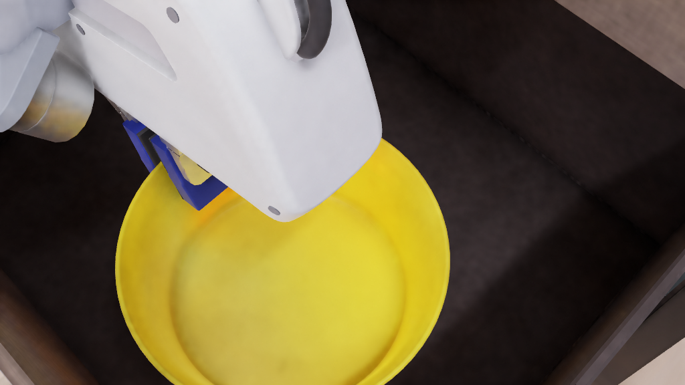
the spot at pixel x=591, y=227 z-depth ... 43.1 cm.
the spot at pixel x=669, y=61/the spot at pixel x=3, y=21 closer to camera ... The spot at pixel x=3, y=21.
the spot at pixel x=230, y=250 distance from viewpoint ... 30.9 cm.
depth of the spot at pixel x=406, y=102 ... 47.0 cm.
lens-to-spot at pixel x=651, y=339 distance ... 33.5 cm.
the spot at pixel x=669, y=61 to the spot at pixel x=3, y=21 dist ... 19.1 cm.
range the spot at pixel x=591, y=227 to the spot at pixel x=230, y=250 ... 22.5 cm.
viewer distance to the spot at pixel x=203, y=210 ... 30.9 cm.
